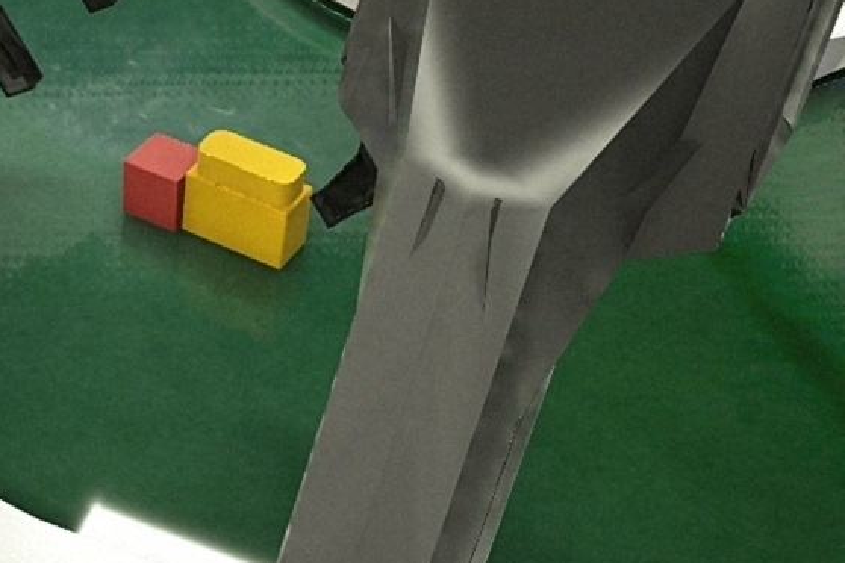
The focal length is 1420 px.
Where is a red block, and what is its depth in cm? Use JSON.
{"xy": [149, 168], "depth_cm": 78.1}
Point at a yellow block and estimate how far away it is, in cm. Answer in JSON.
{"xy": [250, 177], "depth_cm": 76.1}
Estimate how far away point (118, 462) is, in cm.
66.3
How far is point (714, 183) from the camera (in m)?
0.288
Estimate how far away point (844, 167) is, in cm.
95.2
